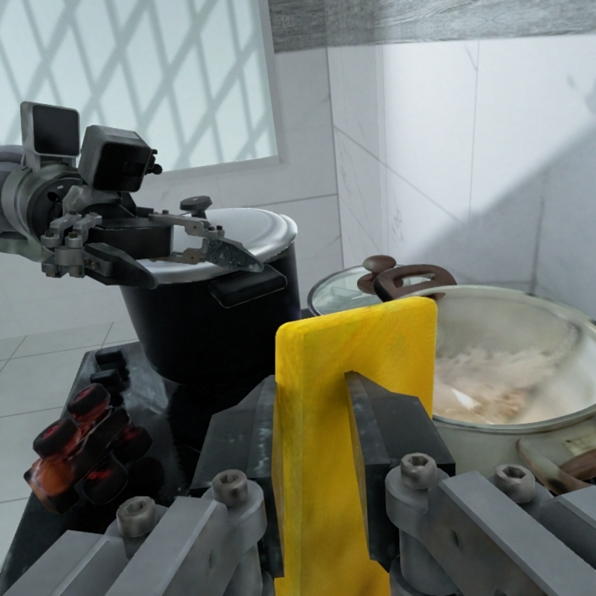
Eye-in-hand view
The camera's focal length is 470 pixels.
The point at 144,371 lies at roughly 66.1cm from the camera.
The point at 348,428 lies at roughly 13.6cm from the camera.
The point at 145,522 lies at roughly 6.5cm from the camera.
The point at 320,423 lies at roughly 12.6cm from the camera.
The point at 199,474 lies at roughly 8.1cm from the camera.
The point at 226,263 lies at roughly 36.2cm from the camera.
